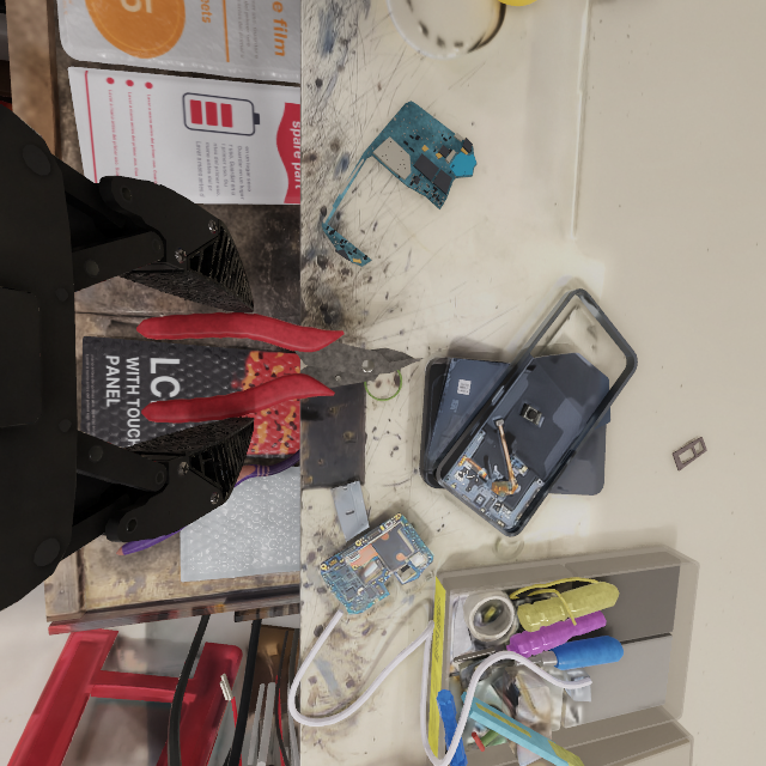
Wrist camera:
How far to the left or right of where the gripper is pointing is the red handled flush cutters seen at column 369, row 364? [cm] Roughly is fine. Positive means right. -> 6
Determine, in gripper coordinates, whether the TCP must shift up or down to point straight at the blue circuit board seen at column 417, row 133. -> up
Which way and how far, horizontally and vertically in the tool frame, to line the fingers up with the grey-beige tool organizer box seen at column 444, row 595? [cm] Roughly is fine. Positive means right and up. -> 11, -16
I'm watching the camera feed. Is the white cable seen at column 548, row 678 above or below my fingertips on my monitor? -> below
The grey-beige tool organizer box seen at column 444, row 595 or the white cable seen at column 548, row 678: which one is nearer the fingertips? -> grey-beige tool organizer box
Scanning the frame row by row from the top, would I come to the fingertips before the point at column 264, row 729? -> yes
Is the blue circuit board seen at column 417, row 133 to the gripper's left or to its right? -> right
